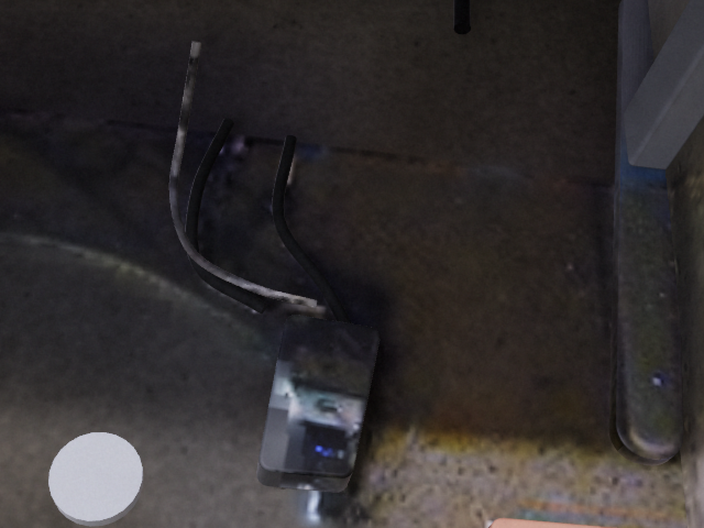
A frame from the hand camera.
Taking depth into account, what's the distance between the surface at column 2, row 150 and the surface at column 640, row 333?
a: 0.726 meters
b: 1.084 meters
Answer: a
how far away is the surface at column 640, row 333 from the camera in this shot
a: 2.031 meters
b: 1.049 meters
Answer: b
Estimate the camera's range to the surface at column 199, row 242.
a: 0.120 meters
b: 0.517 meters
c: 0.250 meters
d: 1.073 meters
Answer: d
